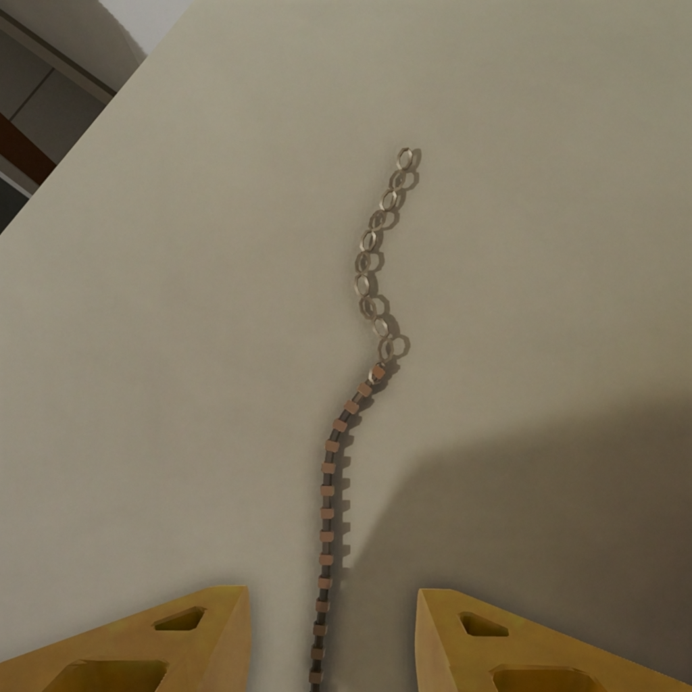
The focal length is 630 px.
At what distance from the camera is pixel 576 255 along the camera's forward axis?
12.0cm

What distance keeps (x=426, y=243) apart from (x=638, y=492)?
0.060m

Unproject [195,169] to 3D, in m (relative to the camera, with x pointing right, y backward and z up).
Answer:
(-0.028, -0.119, 0.033)

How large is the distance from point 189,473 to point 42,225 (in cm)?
5.3

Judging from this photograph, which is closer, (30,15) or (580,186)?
(580,186)

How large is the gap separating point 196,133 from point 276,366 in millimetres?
47

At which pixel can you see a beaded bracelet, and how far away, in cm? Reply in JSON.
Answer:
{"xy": [333, 445], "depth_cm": 11.2}

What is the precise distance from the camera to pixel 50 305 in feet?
0.377

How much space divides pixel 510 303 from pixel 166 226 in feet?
0.217

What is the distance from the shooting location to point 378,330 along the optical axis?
0.383 feet

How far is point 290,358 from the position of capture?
0.116 metres

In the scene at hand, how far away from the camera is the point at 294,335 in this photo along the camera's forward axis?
11.6cm

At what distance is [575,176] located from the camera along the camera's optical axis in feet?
0.399

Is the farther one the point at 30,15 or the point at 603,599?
the point at 30,15

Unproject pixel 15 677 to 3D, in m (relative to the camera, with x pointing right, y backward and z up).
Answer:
(-0.034, -0.065, -0.034)

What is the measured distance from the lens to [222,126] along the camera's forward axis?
120mm

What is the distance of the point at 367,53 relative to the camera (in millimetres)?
123
